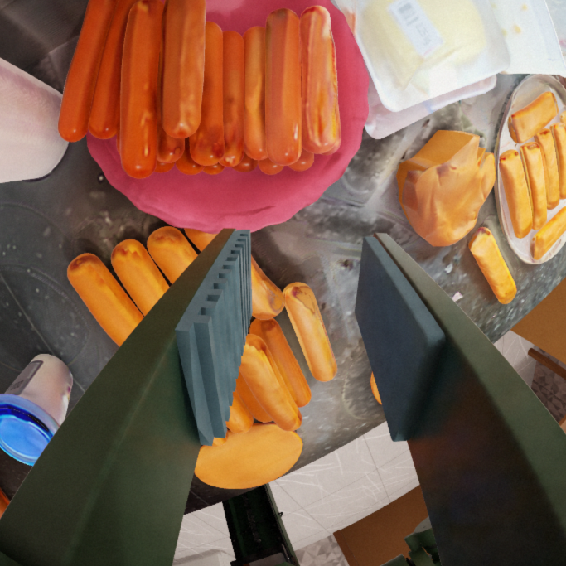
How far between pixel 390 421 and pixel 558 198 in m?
0.533

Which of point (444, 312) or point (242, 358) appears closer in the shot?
point (444, 312)

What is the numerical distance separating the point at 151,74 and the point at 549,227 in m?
0.549

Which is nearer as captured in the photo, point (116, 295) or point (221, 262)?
point (221, 262)

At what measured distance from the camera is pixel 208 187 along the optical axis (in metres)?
0.244

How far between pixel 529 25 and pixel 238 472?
2.102ft

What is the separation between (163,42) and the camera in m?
0.147

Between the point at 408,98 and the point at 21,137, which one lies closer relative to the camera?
the point at 21,137

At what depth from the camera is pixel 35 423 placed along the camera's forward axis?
183 millimetres

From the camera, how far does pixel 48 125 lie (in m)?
0.160

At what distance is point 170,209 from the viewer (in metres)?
0.220

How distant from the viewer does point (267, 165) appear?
0.774ft

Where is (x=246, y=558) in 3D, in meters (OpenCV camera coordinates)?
(-0.090, 0.642, 0.565)

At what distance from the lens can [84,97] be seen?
155mm

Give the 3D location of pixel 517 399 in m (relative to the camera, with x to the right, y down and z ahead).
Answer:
(0.025, 0.013, 0.027)

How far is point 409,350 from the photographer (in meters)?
0.046

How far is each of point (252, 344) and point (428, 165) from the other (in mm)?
220

